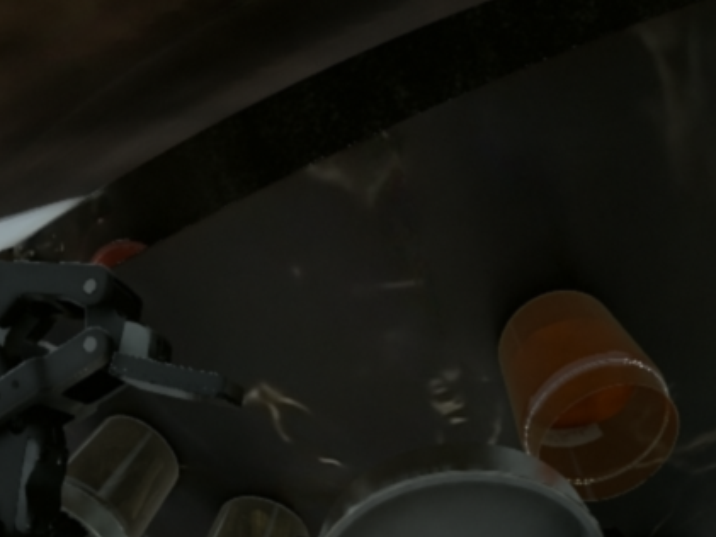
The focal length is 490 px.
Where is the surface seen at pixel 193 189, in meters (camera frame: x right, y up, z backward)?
(-0.366, 0.166, -1.042)

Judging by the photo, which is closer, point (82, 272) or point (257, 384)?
point (82, 272)

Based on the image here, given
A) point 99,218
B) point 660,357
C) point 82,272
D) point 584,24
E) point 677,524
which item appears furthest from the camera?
point 99,218

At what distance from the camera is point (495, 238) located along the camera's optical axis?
289 mm

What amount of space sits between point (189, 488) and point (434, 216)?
1.036ft

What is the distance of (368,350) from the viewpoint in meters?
0.324

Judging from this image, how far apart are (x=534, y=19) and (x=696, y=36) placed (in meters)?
0.732

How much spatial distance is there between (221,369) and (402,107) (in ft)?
2.418

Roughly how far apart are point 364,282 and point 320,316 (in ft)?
0.125

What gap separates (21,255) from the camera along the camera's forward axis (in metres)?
1.159

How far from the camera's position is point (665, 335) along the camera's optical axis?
293mm

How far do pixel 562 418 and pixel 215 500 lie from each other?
296 mm

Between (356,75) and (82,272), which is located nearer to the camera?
(82,272)

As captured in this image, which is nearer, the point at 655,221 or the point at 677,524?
the point at 655,221

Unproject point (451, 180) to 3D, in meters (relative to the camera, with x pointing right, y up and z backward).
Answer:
(0.055, 0.051, -0.283)

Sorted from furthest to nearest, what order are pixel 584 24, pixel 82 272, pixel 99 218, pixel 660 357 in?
pixel 99 218, pixel 584 24, pixel 660 357, pixel 82 272

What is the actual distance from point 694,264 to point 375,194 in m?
0.218

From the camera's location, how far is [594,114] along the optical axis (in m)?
0.258

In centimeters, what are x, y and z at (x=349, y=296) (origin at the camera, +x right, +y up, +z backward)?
(-0.5, -1.8, -31.4)

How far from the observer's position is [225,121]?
99.0cm

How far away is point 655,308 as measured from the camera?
288mm

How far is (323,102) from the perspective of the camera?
0.956 m

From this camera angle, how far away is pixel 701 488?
33.1cm
